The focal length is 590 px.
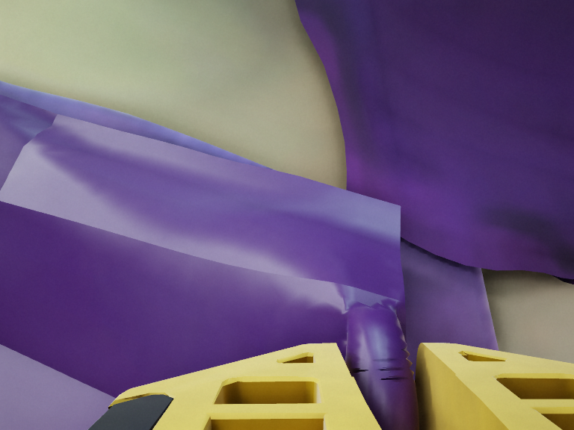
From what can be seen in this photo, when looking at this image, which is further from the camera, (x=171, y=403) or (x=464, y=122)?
(x=464, y=122)

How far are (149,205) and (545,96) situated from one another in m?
0.103

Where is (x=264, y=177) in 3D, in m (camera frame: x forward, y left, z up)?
(0.135, 0.005, 0.009)

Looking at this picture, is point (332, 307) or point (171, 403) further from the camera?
point (332, 307)

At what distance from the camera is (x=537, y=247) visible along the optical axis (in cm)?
14.8

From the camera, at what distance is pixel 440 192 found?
152mm

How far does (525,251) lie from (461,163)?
28 millimetres

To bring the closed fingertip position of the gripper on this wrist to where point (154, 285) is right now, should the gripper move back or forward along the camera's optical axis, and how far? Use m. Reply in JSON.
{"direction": "forward", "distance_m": 0.034}

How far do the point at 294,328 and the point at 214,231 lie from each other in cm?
3.2

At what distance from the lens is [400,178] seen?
0.152 meters

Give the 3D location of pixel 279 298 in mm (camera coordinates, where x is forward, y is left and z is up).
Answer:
(107, 1, -15)

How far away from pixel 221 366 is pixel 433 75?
115 mm

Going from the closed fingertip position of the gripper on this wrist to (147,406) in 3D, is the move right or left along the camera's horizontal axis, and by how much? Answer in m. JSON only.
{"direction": "left", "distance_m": 0.027}

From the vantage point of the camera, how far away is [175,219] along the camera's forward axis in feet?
0.430

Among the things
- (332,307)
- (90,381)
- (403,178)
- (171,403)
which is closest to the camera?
(171,403)

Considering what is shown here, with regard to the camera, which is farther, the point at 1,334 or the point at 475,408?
the point at 1,334

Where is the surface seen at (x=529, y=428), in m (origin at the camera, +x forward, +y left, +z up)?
(0.050, -0.021, -0.018)

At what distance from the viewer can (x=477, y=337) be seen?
0.141m

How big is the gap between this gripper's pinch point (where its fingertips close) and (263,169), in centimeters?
6.0

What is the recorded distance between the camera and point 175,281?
0.123m

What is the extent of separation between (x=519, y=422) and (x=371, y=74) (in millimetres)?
126

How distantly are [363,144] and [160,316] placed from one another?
69 mm

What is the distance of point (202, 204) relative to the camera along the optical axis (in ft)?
0.437

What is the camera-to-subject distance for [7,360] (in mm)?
142

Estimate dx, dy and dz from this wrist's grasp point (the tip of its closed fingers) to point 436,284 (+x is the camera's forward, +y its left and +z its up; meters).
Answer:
(0.054, -0.023, 0.007)

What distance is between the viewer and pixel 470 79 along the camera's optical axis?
6.18 inches

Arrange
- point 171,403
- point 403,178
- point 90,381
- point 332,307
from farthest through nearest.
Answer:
1. point 403,178
2. point 90,381
3. point 332,307
4. point 171,403
